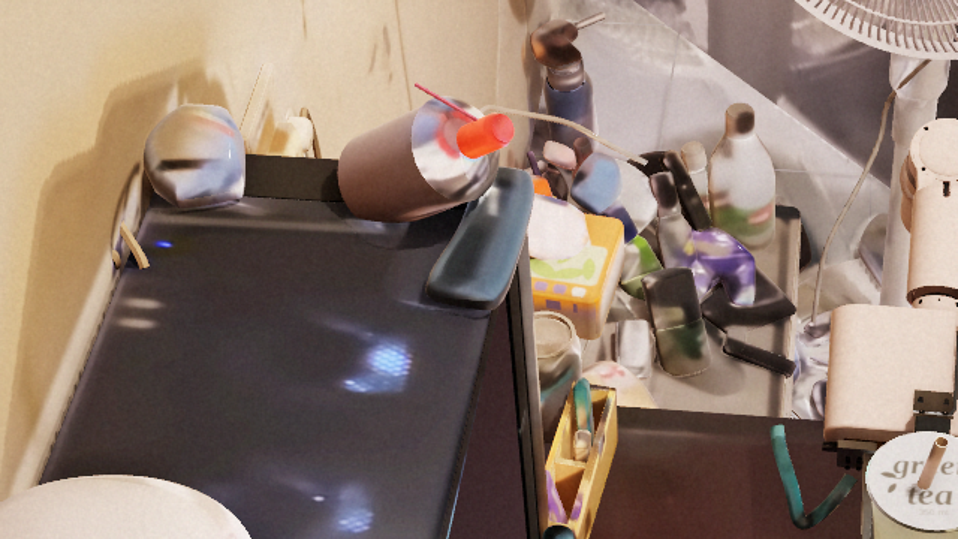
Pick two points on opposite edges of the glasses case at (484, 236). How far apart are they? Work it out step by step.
Physical span: about 4.1 cm
Edge pixels: (458, 228), (521, 249)
Apparent span = sqrt((521 - 458)^2 + (249 - 228)^2) = 66 px
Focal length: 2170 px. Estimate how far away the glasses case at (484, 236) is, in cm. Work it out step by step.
Depth = focal length * physical span / apparent span = 2170 * 4.1 / 66 = 134.8 cm
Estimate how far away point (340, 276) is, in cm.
129.2
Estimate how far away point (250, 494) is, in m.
1.176
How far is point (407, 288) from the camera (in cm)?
128.0
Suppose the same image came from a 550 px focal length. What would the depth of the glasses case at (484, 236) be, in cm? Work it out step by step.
Depth = focal length * physical span / apparent span = 550 * 4.1 / 66 = 34.2 cm
